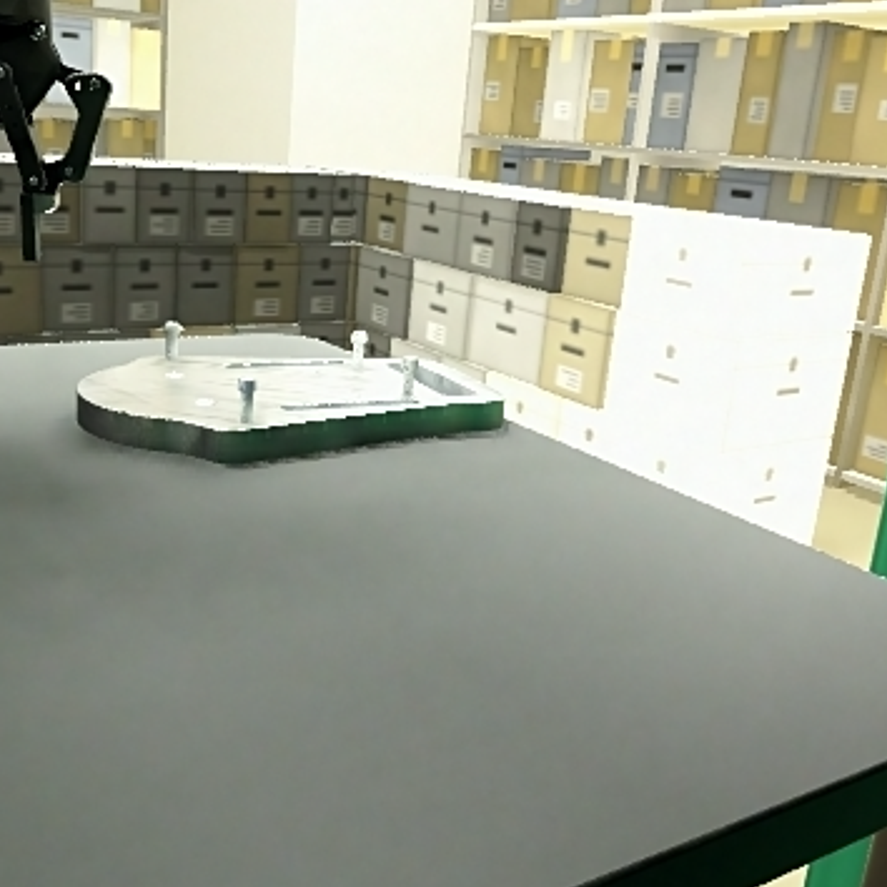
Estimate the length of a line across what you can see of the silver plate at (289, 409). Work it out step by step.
True size ~ 27.5 cm
Edges: (78, 388), (503, 405)
Apparent size = sqrt((503 - 78)**2 + (405 - 388)**2) = 425 px
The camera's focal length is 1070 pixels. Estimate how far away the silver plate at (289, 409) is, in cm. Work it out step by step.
Depth = focal length * true size / apparent size = 1070 * 27.5 / 425 = 69.2 cm
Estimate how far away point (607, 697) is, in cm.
38.8
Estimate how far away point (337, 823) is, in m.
0.309
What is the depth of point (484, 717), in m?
0.369
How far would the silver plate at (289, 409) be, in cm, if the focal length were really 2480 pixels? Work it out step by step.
Depth = focal length * true size / apparent size = 2480 * 27.5 / 425 = 160.5 cm
